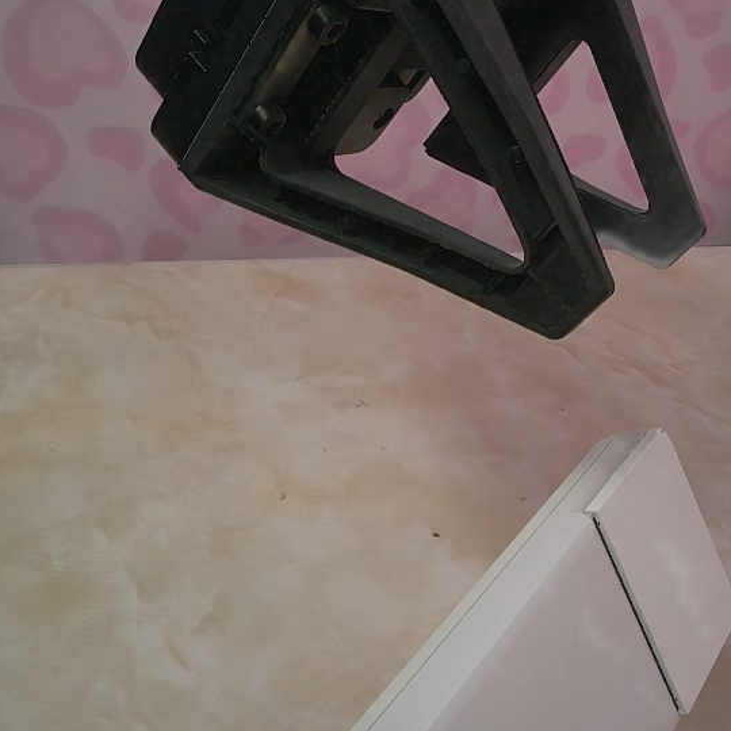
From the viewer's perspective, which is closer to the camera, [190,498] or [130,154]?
[190,498]

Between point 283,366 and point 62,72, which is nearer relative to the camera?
point 283,366

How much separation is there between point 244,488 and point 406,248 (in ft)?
0.73

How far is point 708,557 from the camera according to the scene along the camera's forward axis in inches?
8.00

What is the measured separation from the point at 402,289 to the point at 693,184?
0.32 meters

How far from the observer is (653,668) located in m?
0.18

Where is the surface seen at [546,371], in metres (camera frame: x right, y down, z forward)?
(0.100, 0.003, 0.478)

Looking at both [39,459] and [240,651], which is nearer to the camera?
[240,651]

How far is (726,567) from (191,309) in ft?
1.02

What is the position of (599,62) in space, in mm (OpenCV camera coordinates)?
(58, -75, 216)

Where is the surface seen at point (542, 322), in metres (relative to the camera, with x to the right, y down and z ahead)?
(0.032, -0.008, 0.158)

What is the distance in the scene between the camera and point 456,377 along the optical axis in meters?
0.47

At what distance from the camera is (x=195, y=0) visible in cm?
16.8

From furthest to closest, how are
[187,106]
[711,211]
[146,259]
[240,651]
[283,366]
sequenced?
[711,211] → [146,259] → [283,366] → [240,651] → [187,106]

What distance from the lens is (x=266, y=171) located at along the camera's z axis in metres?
0.16

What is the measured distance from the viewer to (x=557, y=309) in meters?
0.16

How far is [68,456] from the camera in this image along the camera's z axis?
14.93 inches

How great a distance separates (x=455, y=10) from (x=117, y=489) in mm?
277

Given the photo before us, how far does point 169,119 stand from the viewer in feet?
0.55

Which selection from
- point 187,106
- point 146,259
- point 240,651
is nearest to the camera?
point 187,106

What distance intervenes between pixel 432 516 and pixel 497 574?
0.654 feet

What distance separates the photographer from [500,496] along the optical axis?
38.3 cm

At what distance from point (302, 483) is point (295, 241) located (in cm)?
31.8
